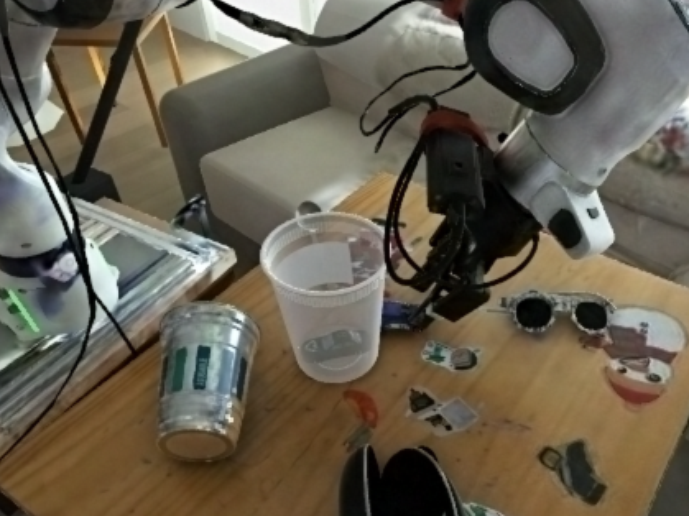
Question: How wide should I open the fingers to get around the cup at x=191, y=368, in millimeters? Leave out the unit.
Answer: 75

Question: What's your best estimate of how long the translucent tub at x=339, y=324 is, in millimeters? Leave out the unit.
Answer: 164

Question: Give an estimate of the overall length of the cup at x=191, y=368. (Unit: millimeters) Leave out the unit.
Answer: 144

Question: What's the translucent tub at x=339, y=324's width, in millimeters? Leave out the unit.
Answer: 95

